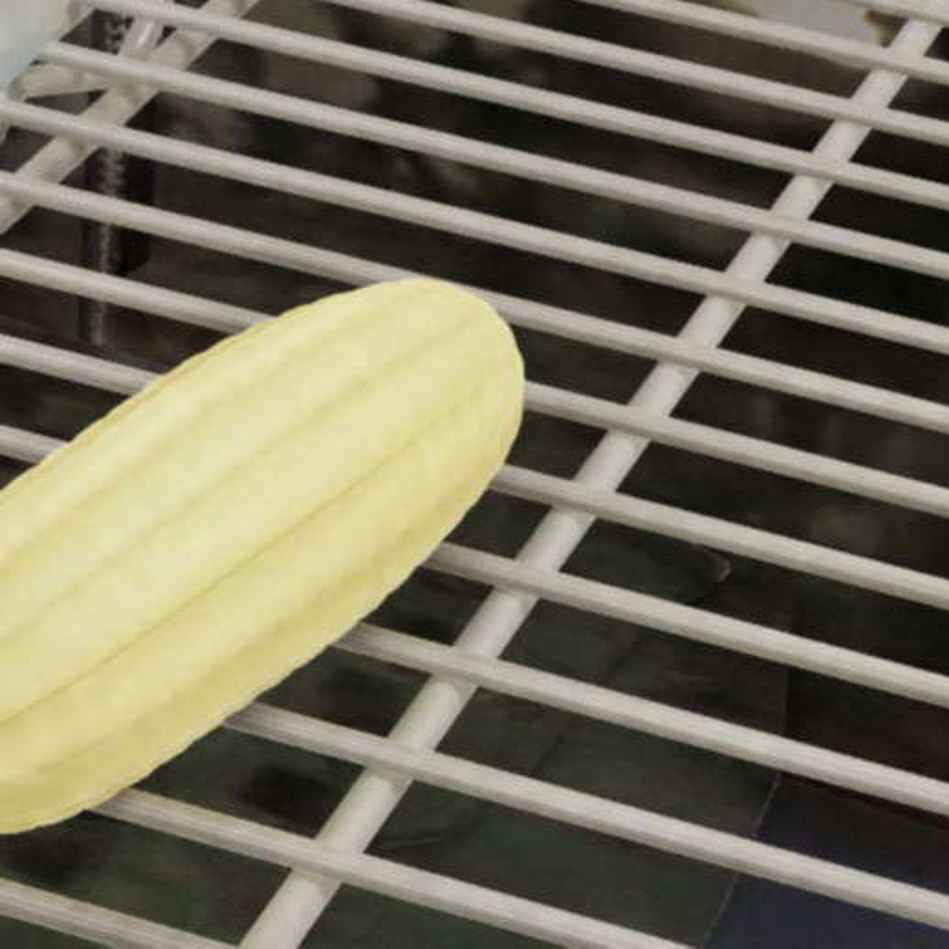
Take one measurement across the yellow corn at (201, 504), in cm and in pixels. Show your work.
Physical size ≈ 3.4 cm
Edge pixels: (126, 399), (311, 659)
Size in the image = √((311 − 126)² + (659 − 399)²) = 319 px
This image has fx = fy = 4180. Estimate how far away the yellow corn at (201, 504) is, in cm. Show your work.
Distance = focal length × physical size / size in the image = 4180 × 3.4 / 319 = 44.6 cm
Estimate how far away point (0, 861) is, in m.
0.978
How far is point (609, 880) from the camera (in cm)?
101.5
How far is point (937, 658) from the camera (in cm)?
115.8
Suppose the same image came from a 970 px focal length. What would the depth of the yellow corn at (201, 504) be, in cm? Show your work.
Distance = focal length × physical size / size in the image = 970 × 3.4 / 319 = 10.3 cm
